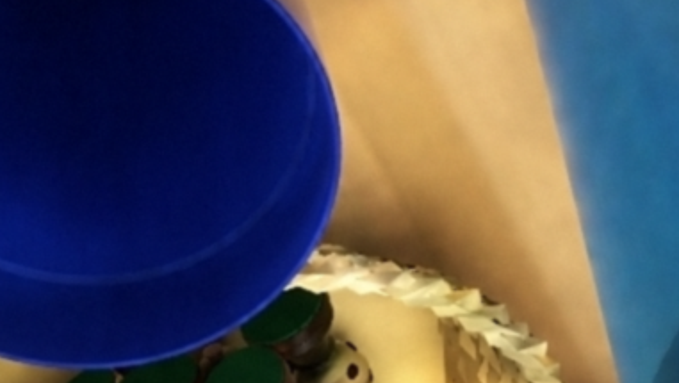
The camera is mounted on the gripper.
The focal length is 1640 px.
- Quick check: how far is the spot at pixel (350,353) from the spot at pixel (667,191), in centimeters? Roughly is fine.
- 30 centimeters.
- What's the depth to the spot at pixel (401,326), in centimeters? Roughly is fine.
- 48 centimeters.
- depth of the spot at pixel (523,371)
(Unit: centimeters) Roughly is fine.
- 44 centimeters.
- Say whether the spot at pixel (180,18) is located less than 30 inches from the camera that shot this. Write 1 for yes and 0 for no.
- 1
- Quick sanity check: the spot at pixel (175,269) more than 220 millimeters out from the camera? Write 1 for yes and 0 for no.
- 1
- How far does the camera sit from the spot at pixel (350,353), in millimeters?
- 471 millimeters.
